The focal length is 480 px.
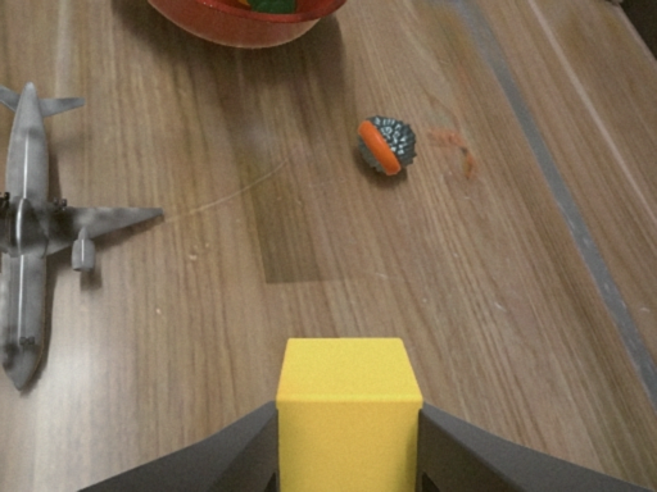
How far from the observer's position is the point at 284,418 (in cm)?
8.7

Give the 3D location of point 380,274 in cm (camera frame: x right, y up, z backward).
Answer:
(3.1, -1.7, -28.7)

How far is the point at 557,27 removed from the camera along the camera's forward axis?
52.4 cm

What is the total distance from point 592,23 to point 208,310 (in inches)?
22.35

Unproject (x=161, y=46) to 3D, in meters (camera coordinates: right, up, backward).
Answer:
(-0.108, 0.129, -0.311)

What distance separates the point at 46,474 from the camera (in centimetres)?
18.7

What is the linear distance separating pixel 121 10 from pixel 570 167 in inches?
14.30

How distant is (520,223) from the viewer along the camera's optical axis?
35.2 cm

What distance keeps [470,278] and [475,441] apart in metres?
0.257

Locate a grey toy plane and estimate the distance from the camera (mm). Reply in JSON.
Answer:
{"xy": [25, 301], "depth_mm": 193}

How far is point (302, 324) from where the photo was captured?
10.00 inches

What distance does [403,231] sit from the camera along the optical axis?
0.309 m

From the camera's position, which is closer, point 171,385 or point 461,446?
point 461,446

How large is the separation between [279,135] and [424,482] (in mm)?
257

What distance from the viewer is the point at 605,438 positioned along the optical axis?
288mm

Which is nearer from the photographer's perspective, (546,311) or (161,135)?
(161,135)

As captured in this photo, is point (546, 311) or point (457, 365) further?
point (546, 311)

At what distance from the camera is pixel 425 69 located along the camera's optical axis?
0.401 meters
